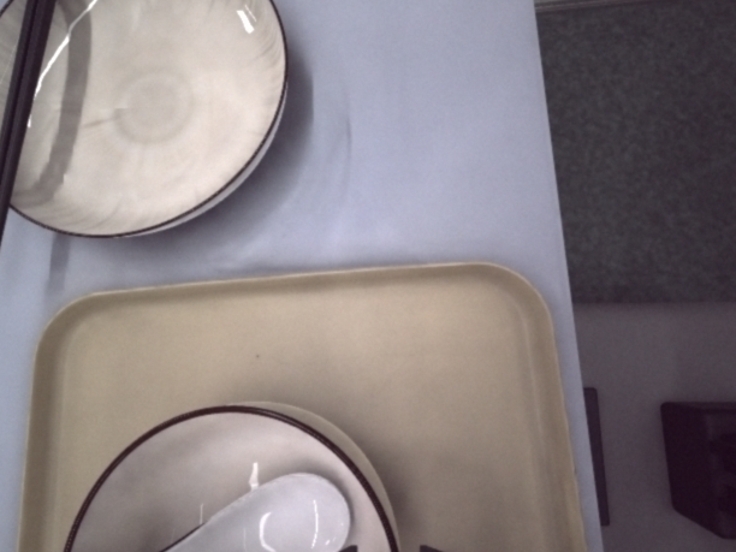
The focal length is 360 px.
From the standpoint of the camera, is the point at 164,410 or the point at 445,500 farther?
the point at 164,410

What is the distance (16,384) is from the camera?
7.96 inches

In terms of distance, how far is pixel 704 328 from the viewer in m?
0.56

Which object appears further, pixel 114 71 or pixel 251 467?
pixel 114 71

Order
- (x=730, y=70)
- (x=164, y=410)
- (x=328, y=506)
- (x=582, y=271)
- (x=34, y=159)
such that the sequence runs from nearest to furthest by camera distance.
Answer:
(x=328, y=506)
(x=164, y=410)
(x=34, y=159)
(x=582, y=271)
(x=730, y=70)

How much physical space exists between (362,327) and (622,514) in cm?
59.9

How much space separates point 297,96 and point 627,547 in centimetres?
71.9

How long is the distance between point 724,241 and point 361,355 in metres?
0.98

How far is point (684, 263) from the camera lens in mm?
768

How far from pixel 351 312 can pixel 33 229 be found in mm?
202

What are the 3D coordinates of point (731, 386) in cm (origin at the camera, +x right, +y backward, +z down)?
(55.9, -53.6, 17.2)

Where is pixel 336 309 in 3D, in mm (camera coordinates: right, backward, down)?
(-17, -193, 19)

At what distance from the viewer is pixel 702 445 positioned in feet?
1.50

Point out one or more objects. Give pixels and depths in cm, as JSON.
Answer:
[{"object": "black chopstick", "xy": [13, 152], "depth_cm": 19.2}]

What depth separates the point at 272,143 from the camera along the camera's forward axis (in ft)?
0.72

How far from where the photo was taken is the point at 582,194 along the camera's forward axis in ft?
2.69

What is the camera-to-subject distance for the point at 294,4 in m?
0.24

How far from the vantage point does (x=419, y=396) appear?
7.08 inches
